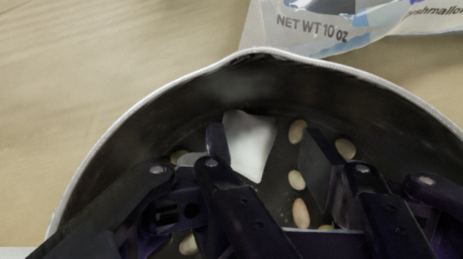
What is the fingertip distance to pixel (412, 3), in inches? Roughly is fine. Number only.
4
Is pixel (204, 131) positioned to the left or right of the gripper in this frame?
left
Figure out the distance from the fingertips to pixel (243, 85). Report lengths in inches. Roughly is fine. Number only.
1
